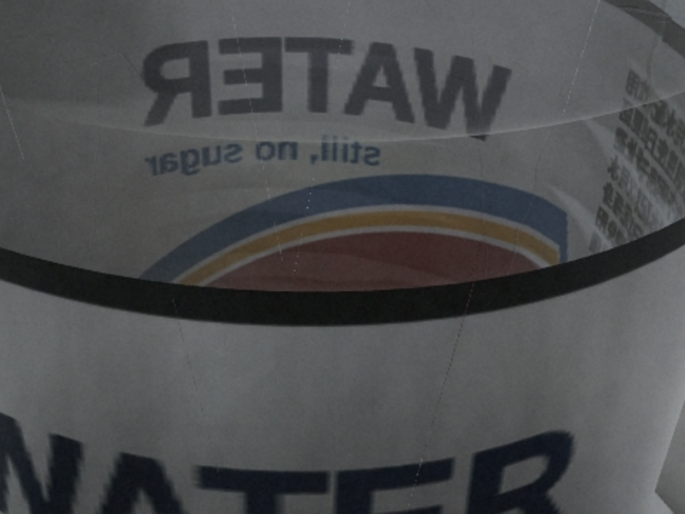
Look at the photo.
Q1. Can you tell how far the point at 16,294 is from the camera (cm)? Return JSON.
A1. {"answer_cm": 5.4}

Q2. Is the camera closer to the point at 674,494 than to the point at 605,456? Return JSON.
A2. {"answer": false}

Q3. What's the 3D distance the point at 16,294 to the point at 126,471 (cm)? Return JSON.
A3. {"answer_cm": 1.1}

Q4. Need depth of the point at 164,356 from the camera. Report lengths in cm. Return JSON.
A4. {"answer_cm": 5.2}

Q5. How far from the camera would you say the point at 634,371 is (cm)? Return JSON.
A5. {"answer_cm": 6.1}

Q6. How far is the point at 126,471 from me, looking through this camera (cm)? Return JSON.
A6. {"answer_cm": 5.7}

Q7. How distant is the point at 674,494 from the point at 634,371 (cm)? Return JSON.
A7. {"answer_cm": 25.8}

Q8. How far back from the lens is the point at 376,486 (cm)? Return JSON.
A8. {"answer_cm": 5.7}

